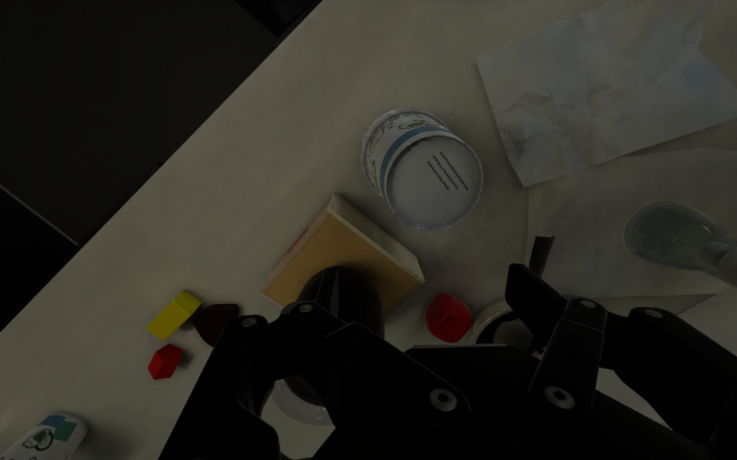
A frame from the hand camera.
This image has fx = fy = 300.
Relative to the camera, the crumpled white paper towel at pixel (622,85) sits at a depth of 318 millimeters.
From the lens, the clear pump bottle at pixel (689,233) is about 316 millimeters away.
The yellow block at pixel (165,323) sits 384 millimeters from the camera.
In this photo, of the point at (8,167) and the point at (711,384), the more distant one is the point at (8,167).
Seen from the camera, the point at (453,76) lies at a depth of 315 millimeters.
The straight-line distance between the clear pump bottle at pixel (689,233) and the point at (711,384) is 341 millimeters.
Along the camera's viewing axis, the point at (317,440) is 512 millimeters out.
